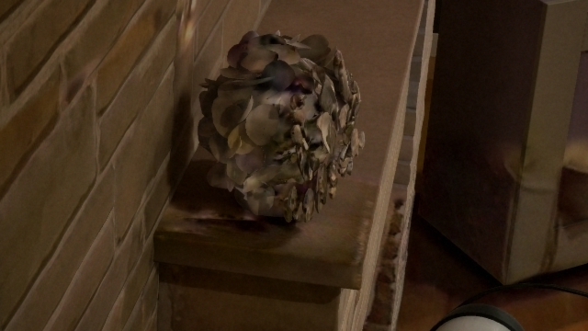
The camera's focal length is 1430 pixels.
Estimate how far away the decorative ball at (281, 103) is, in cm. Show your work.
Physical span ≈ 22.4 cm
Edges: (279, 216), (283, 35)
Apparent span = √((283 − 279)² + (216 − 35)²) = 181 px
Depth = focal length × physical span ÷ apparent span = 1430 × 22.4 ÷ 181 = 177.0 cm
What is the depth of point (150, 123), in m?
1.621
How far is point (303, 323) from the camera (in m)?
1.782
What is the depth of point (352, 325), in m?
2.119
